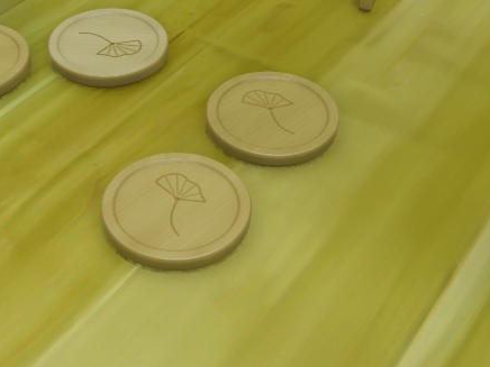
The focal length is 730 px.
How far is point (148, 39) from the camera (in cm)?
46.8
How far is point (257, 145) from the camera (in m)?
0.403
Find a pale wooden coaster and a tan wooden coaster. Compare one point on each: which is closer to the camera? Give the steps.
Pale wooden coaster: pixel (144, 47), depth ≈ 46.3 cm
Tan wooden coaster: pixel (256, 115), depth ≈ 42.0 cm
Depths: 42.0 < 46.3
Closer: tan wooden coaster
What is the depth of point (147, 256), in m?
0.350
